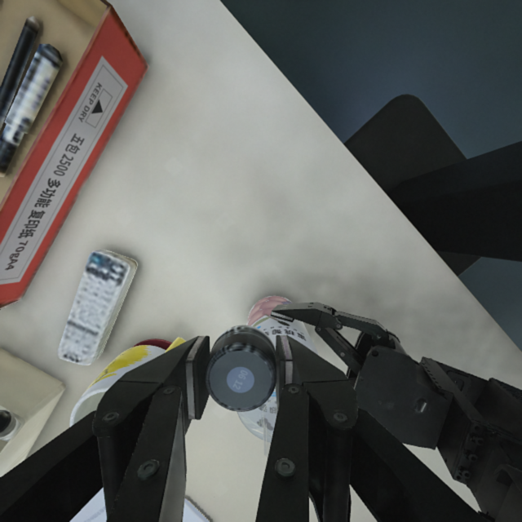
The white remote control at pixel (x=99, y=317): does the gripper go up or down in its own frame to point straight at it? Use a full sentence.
In the gripper's frame, pointing straight at the white remote control at pixel (x=99, y=317) requires the gripper to move down.
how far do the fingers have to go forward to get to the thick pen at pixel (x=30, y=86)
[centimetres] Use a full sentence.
In the pointing direction, the distance still to close between the jaws and the thick pen at pixel (x=30, y=86) is 17.2 centimetres.
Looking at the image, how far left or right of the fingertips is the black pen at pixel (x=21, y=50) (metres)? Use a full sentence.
In the left-right direction, the black pen at pixel (x=21, y=50) is displaced from the claw by 0.247 metres to the left.
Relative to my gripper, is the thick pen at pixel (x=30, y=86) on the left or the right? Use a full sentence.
The thick pen at pixel (x=30, y=86) lies to the gripper's left.
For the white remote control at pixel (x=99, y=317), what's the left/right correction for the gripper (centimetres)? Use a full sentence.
The left/right displacement of the white remote control at pixel (x=99, y=317) relative to the tool tip is 18.0 centimetres to the left.
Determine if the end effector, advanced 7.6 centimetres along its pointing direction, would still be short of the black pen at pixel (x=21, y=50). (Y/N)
Y.
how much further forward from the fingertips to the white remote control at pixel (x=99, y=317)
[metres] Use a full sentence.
The along-axis distance from the fingertips to the white remote control at pixel (x=99, y=317) works out to 0.171 metres.
